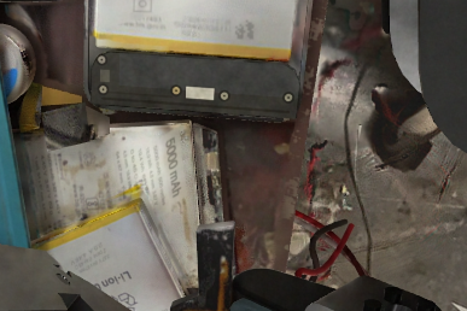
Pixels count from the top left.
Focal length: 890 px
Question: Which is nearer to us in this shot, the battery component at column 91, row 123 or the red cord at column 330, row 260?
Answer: the battery component

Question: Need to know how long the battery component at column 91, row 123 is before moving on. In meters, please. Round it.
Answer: about 0.02 m

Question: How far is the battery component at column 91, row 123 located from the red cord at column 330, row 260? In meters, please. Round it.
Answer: about 0.20 m

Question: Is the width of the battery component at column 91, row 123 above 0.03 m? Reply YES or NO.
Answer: NO

